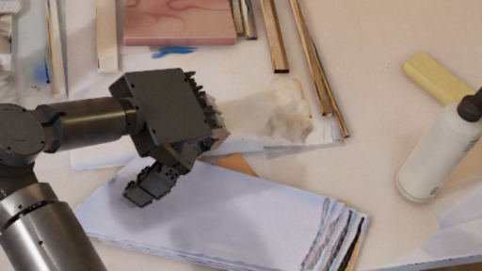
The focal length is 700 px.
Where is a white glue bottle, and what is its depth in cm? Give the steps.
Location: (435, 164)
Opposite edges: (420, 140), (456, 167)
Apparent size = sqrt((456 - 420)^2 + (167 - 140)^2) = 45 px
Real size: about 6.0 cm
Distance = focal length * real size / apparent size = 700 * 6.0 / 45 = 93.3 cm
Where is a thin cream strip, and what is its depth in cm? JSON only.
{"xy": [55, 39], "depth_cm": 109.3}
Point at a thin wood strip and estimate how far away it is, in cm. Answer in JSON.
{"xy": [327, 111], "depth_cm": 107.5}
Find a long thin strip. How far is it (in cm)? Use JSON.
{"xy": [247, 16], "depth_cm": 114.8}
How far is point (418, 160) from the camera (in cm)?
96.5
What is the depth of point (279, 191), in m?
0.972
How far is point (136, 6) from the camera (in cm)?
111.0
